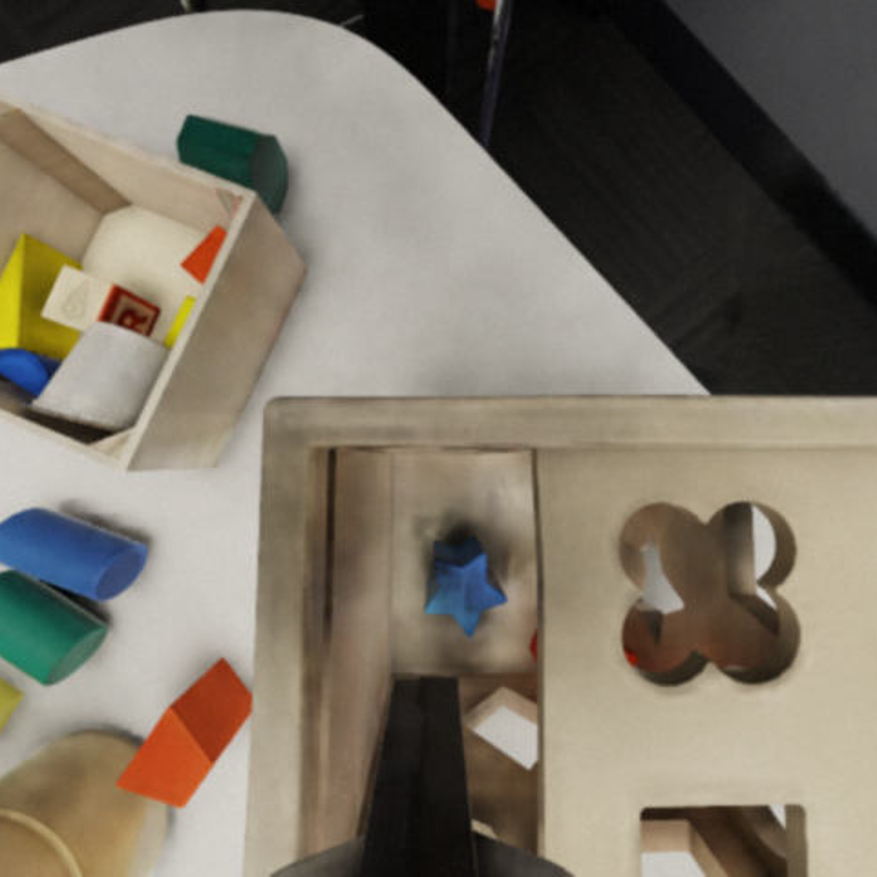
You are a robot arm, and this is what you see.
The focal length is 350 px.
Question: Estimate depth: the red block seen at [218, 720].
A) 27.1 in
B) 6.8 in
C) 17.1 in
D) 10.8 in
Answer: B)

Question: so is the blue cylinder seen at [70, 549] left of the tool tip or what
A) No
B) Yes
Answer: B)

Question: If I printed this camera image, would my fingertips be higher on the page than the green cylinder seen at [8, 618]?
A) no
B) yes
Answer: A)

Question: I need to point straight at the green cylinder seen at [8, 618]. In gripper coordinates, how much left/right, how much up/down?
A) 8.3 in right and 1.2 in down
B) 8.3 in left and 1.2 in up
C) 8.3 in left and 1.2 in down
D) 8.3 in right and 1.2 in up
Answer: C)

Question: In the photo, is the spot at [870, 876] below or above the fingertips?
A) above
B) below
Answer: B)

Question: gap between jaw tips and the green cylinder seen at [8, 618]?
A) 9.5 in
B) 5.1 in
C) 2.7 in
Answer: A)

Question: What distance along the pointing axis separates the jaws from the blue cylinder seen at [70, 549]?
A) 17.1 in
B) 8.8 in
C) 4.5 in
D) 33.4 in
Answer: C)

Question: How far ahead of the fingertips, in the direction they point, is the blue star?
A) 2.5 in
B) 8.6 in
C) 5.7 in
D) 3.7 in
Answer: D)

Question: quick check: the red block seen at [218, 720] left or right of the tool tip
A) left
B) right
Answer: A)

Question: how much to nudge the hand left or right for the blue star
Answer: 0.5 in right

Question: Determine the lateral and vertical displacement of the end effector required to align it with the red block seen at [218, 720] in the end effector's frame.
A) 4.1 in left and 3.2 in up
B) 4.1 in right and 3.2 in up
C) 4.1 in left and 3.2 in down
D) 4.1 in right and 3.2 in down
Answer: C)

